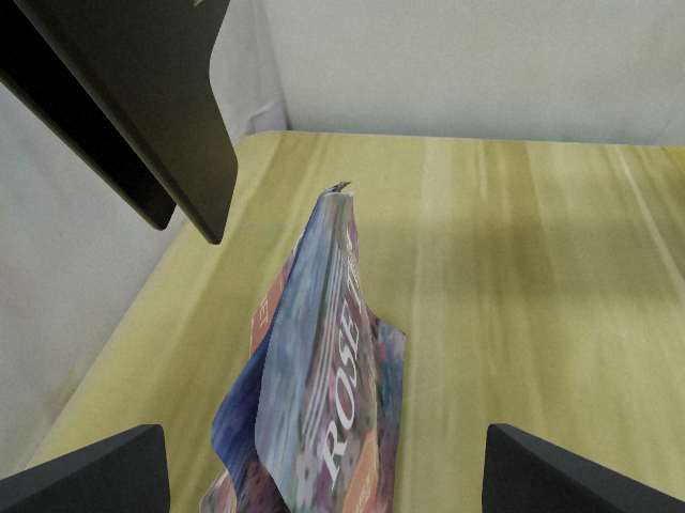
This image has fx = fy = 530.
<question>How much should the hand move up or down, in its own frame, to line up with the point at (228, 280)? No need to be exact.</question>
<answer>6cm down</answer>
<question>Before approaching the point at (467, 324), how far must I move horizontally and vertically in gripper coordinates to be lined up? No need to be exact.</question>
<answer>8cm right, then 8cm down</answer>
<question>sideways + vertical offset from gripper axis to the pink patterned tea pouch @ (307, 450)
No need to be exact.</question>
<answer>1cm left, then 4cm down</answer>
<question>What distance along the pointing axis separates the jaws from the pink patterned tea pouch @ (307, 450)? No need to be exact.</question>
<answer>approximately 6cm</answer>
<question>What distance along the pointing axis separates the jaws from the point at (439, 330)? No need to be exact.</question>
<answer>approximately 23cm</answer>
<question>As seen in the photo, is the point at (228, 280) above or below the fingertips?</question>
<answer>above</answer>
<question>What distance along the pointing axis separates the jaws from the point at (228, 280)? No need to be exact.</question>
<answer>approximately 28cm</answer>
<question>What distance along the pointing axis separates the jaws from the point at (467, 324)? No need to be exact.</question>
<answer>approximately 24cm</answer>
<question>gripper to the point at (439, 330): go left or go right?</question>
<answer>right</answer>
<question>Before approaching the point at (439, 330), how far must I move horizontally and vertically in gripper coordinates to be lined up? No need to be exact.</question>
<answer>6cm right, then 8cm down</answer>
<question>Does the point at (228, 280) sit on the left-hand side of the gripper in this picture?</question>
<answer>yes</answer>
